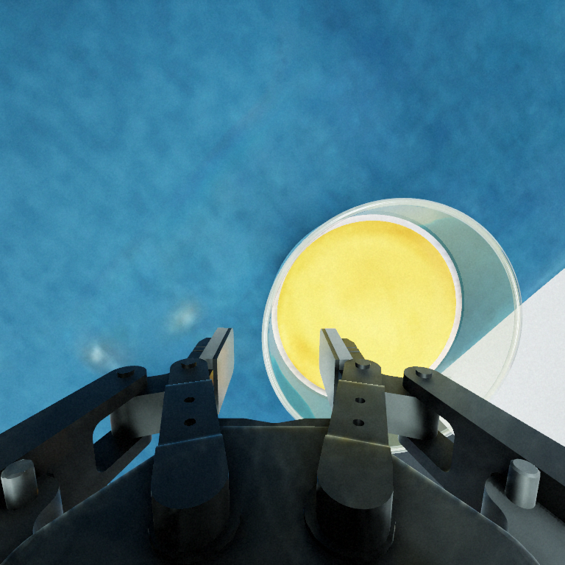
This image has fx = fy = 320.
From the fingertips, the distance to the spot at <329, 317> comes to 0.057 m.
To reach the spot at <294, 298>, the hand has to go right.
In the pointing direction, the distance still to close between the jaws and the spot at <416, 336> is 0.051 m.
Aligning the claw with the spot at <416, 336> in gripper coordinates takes 0.088 m right and 0.012 m down.
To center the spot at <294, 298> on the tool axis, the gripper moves 0.010 m right and 0.014 m up.
